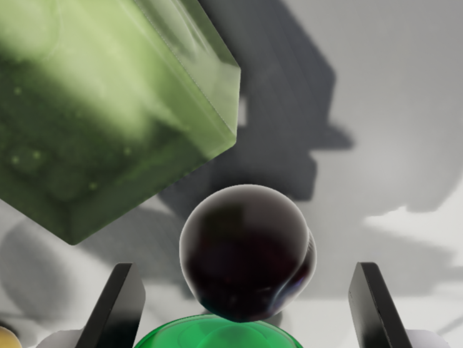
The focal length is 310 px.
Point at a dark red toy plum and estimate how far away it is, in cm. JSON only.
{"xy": [248, 257], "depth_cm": 9.4}
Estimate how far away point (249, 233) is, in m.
0.096
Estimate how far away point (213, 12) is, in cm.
9.2
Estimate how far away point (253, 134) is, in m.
0.118
